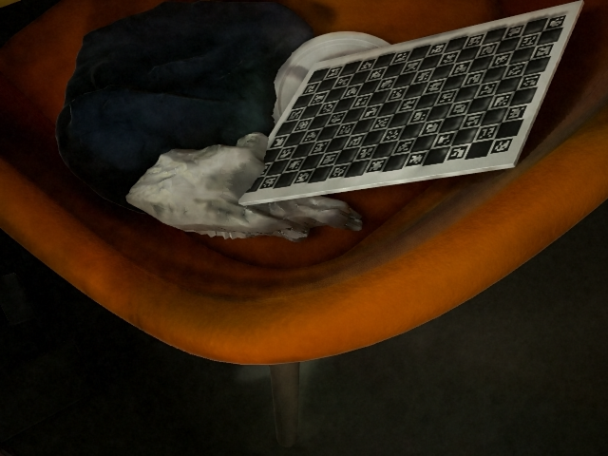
the point at (x=452, y=93) distance from viewpoint	1.002 metres.
the white cloth located at (x=186, y=188) camera depth	1.034 metres.
the calibration board located at (x=348, y=123) camera range	1.061 metres.
the point at (x=204, y=396) depth estimate	1.526 metres.
depth reading for the point at (x=279, y=40)	1.172 metres.
camera range to the point at (x=464, y=84)	1.003 metres.
